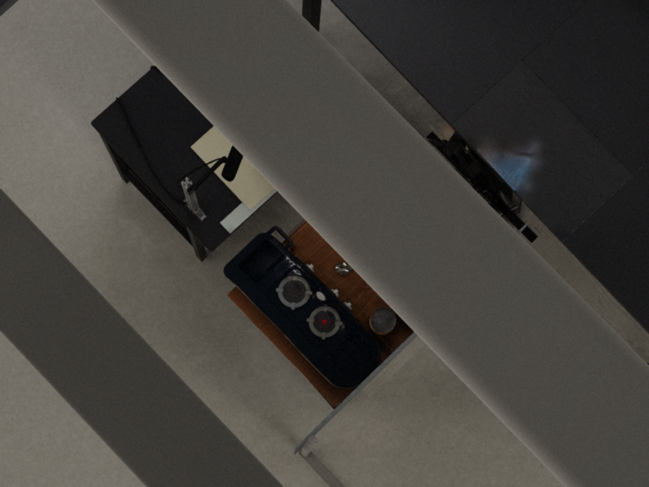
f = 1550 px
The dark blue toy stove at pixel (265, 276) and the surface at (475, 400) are 100 centimetres apart.
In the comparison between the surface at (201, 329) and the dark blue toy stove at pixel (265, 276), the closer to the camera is the dark blue toy stove at pixel (265, 276).
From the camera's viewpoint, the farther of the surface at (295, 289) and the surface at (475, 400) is the surface at (475, 400).
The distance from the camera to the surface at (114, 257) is 472 centimetres.
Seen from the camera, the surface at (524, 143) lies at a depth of 406 centimetres.
